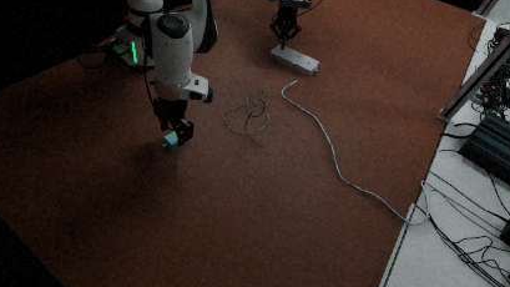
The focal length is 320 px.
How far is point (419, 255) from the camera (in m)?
0.786
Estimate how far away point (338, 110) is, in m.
1.116
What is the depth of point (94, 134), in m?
0.912
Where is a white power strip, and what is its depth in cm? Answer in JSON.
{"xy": [294, 61], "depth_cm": 123.9}
